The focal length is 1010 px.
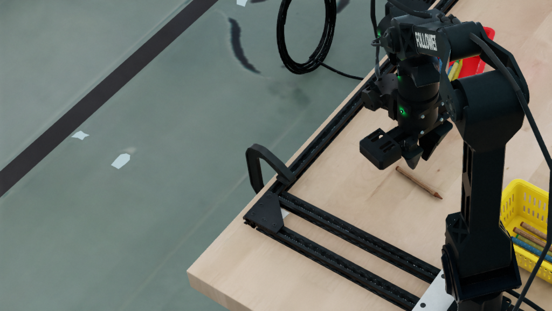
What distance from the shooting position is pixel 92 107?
2936 mm

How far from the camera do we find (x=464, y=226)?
1249 mm

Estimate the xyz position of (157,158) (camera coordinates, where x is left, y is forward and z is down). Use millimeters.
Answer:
(327, 2779, 8)

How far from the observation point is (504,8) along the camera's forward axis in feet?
5.89

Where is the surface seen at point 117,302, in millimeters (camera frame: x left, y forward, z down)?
(389, 2474, 360)

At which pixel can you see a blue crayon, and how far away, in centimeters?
[532, 251], 143.6 centimeters

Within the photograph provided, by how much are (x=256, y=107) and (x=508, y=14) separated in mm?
1189

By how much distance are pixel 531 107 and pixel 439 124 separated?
0.27 m

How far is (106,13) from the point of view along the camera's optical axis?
3213 millimetres

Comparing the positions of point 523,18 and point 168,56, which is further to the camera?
point 168,56

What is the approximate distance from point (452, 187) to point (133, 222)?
1276 mm

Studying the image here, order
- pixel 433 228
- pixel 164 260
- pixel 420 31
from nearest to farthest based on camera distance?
pixel 420 31 → pixel 433 228 → pixel 164 260

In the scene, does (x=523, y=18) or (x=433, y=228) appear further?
(x=523, y=18)

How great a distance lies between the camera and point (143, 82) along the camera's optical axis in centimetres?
298.5

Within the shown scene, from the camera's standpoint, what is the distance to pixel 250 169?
1.62 meters

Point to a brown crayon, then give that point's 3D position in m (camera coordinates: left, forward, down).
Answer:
[411, 177], at (-0.207, 1.549, 0.034)

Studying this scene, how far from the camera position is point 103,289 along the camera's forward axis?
2503 mm

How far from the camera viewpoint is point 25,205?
2.71 meters

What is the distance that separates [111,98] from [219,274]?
157.1 centimetres
